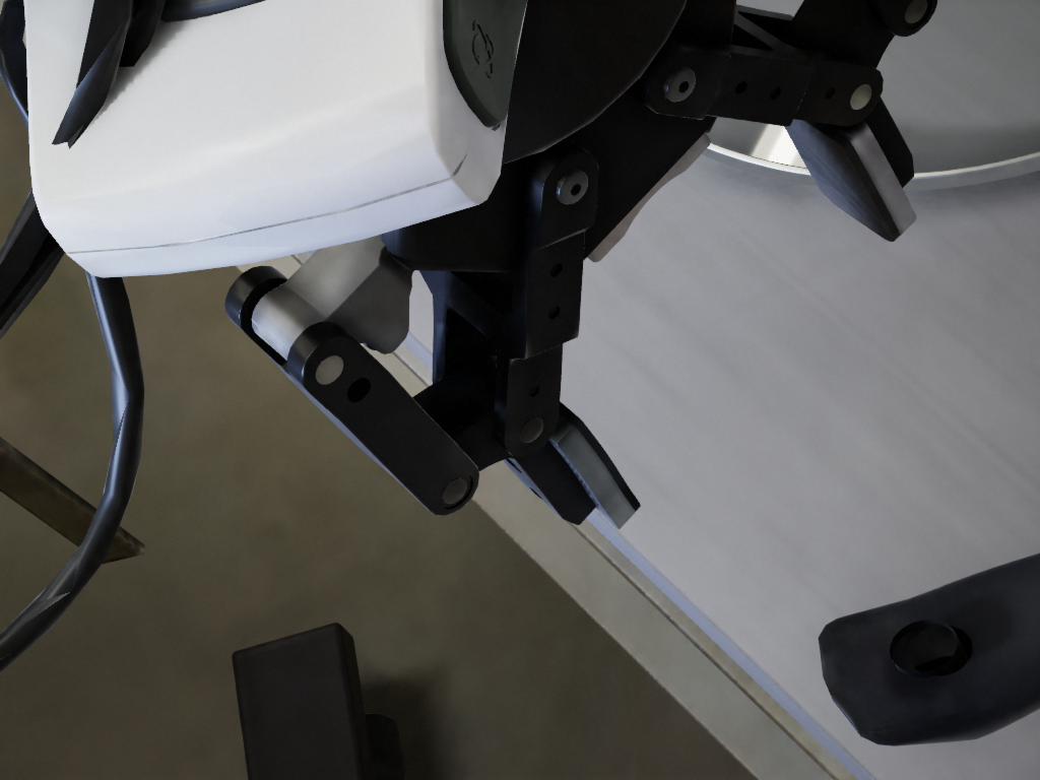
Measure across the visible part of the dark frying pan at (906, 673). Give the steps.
Actual size ≈ 3.2 cm
Opposite edges: (924, 593), (972, 740)
Size in the image = sqrt((972 - 924)^2 + (740 - 593)^2) = 155 px
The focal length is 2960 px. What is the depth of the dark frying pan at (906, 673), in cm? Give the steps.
Depth = focal length * actual size / size in the image = 2960 * 3.2 / 155 = 61.1 cm
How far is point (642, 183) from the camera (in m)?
0.522
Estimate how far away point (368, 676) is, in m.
1.783
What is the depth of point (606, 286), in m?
0.770
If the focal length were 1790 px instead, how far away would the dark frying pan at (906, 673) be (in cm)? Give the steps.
Depth = focal length * actual size / size in the image = 1790 * 3.2 / 155 = 37.0 cm
